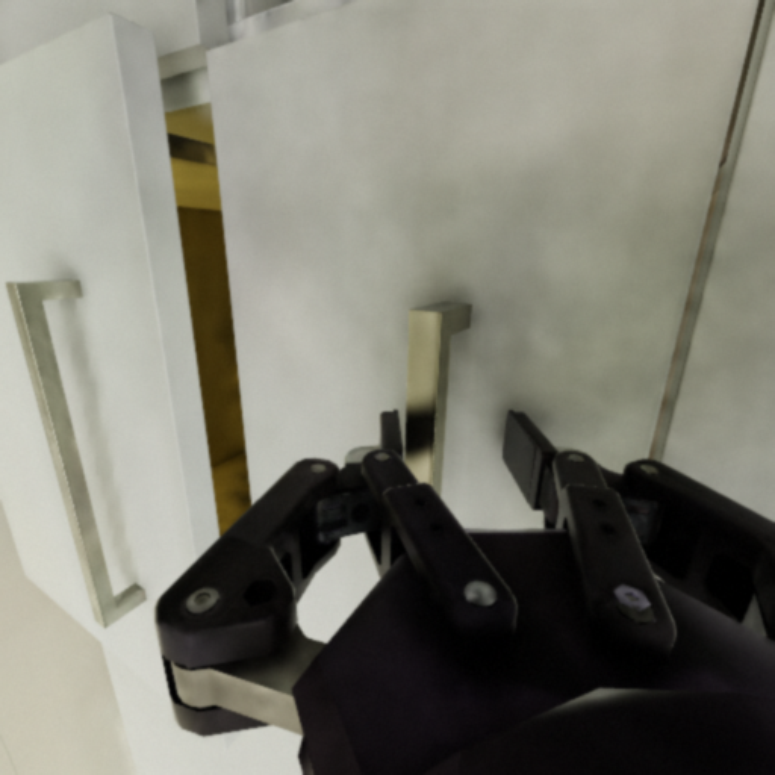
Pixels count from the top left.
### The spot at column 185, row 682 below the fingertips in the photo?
Yes.

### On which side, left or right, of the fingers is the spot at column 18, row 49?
For alignment with the spot at column 18, row 49, the direction of travel is left.

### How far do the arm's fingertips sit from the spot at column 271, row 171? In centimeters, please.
The distance from the fingertips to the spot at column 271, row 171 is 15.0 centimeters.

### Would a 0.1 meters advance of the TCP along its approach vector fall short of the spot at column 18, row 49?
yes

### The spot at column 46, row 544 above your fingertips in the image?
No.

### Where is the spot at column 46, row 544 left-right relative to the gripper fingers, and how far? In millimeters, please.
With respect to the gripper tips, the lateral displacement of the spot at column 46, row 544 is 357 millimeters to the left.

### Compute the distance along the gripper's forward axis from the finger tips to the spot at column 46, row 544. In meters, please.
The axial distance from the jaws to the spot at column 46, row 544 is 0.177 meters.

